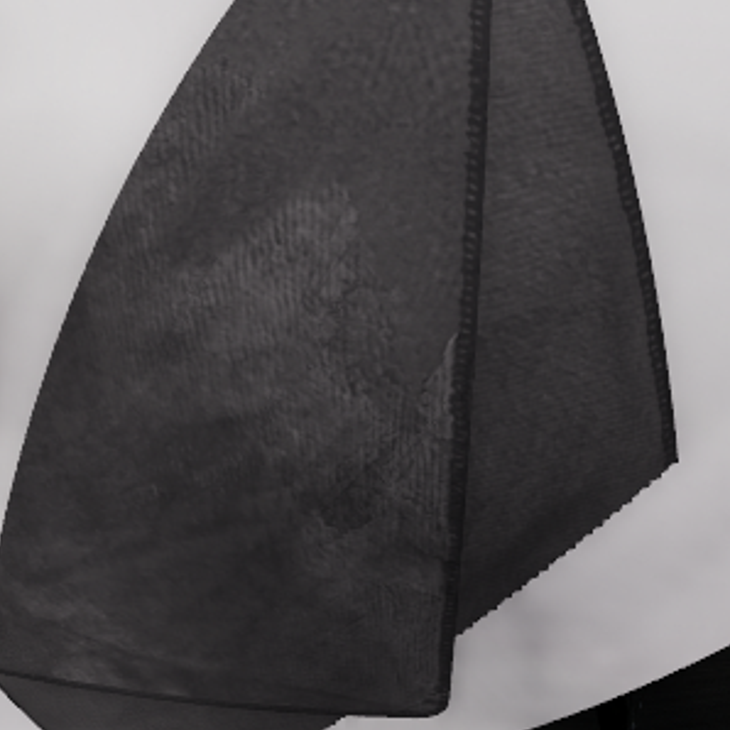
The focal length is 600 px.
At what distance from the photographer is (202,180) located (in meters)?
0.135

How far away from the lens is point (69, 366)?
0.512ft

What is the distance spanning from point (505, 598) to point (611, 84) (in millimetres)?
154

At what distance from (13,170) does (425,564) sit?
16.5cm

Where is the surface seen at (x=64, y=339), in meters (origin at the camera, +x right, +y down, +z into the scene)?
(-0.083, -0.010, 0.153)

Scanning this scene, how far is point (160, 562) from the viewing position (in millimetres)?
180

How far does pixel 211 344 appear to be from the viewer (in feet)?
0.494

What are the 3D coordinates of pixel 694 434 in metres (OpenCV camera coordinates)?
(0.093, 0.017, 0.151)

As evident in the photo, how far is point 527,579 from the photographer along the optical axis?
17.2 cm

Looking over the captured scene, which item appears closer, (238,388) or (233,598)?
(238,388)

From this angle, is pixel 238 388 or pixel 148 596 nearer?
pixel 238 388

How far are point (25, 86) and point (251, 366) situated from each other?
10.0cm

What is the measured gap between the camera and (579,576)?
17.3 cm

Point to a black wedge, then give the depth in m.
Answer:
[339,251], 0.139 m

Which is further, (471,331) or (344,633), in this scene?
(344,633)

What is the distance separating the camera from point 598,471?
0.510ft

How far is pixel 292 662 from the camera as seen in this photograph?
0.634ft

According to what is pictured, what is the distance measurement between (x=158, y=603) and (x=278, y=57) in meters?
0.171
